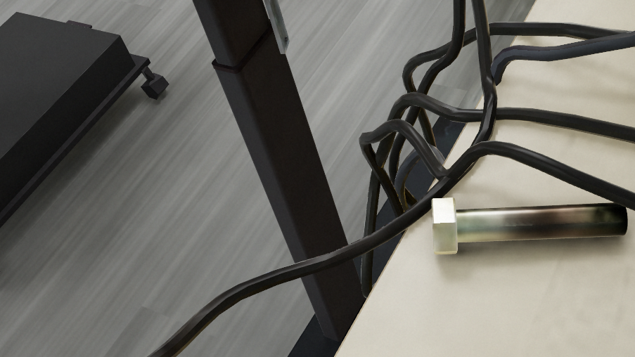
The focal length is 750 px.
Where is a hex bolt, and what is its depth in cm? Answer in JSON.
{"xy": [489, 226], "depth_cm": 22.0}
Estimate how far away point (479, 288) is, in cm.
22.2
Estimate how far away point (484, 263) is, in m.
0.227
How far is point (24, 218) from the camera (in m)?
1.625
